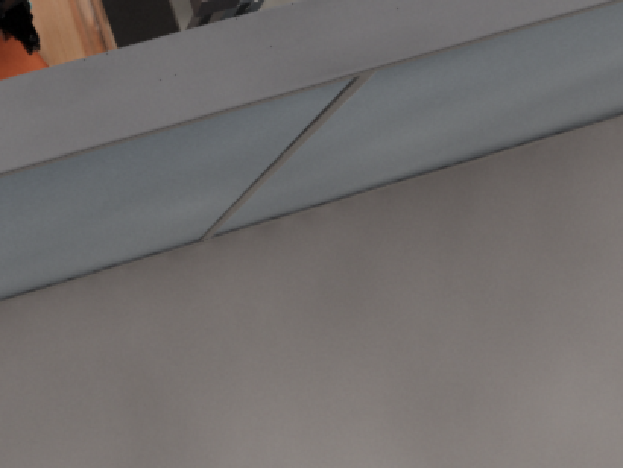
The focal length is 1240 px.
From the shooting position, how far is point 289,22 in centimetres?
88.8

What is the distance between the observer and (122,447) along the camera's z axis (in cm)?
156.3

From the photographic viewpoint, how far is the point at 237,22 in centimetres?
87.8

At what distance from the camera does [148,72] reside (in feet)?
2.81

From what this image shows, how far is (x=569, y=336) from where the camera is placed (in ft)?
5.71

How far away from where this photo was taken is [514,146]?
5.658 ft

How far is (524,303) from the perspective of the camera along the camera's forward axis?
173.3 cm

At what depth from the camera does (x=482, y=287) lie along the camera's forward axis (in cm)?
172.1

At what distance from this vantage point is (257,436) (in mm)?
1609
